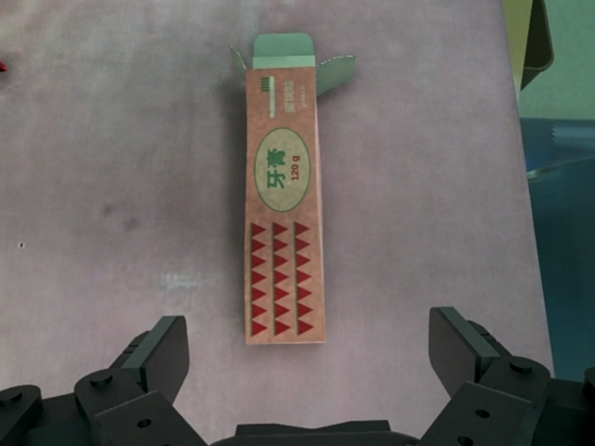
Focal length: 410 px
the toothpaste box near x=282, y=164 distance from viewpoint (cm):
24.7
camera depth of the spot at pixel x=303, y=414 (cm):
24.7
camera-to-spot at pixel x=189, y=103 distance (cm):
30.0
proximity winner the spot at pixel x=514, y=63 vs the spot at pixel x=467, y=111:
spot at pixel x=467, y=111
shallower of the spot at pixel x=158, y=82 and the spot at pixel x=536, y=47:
spot at pixel x=158, y=82
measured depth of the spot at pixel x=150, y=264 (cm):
27.1
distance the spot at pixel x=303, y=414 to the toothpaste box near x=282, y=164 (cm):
15.3
